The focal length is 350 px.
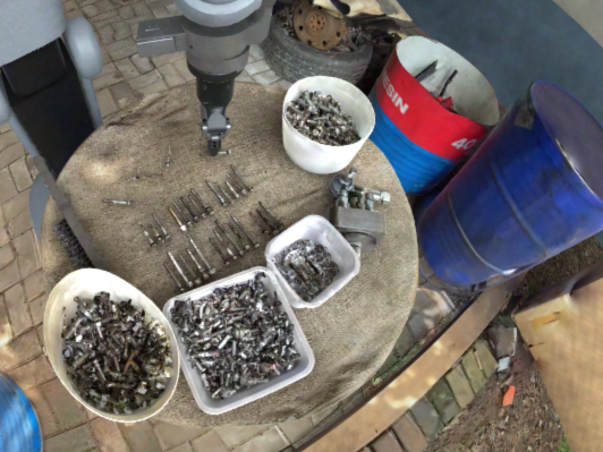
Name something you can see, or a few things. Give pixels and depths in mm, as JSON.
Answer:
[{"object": "blue drum", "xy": [544, 176], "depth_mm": 892}, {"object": "white tub", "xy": [323, 158], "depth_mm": 507}, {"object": "large white rectangular box", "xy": [237, 399], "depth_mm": 359}]

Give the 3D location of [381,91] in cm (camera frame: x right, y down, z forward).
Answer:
(37.2, -60.0, 146.8)

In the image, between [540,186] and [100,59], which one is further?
[540,186]

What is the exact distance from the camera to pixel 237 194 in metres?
0.509

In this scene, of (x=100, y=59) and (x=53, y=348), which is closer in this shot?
(x=53, y=348)

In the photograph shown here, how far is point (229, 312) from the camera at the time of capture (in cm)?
41.5

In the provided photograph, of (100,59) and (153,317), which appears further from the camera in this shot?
(100,59)

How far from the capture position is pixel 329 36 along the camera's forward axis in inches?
64.48

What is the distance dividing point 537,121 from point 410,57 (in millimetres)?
929

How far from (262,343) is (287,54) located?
67.06 inches

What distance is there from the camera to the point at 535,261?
115.6cm

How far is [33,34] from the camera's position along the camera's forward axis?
15.41 inches

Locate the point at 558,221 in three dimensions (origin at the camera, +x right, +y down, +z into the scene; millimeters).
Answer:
(838, -10, 924)

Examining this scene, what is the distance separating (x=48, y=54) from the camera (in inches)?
17.98

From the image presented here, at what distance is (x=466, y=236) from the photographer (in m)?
1.299

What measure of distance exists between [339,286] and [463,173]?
115.0cm

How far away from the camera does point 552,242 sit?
1.014m

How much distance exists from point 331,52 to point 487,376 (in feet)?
5.909
